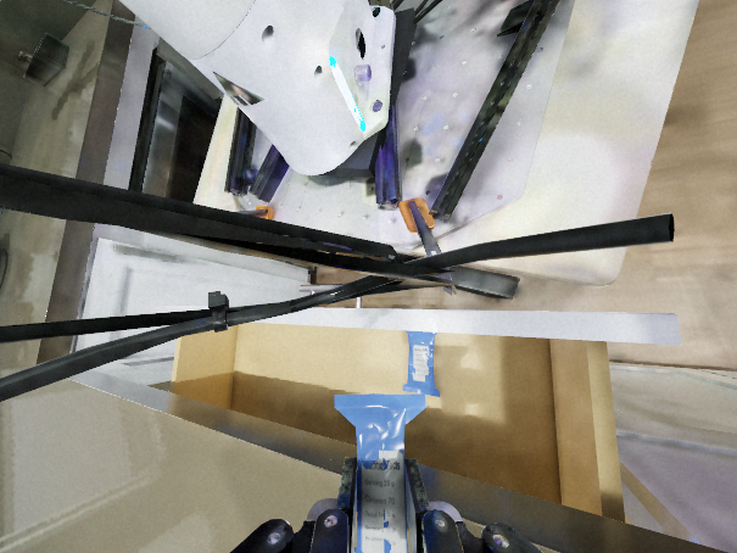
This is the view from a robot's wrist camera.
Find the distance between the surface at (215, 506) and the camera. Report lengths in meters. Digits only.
0.211
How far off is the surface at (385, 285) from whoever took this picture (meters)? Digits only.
0.083
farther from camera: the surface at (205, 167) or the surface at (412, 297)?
surface at (412, 297)
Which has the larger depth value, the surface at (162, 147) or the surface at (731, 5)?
surface at (731, 5)
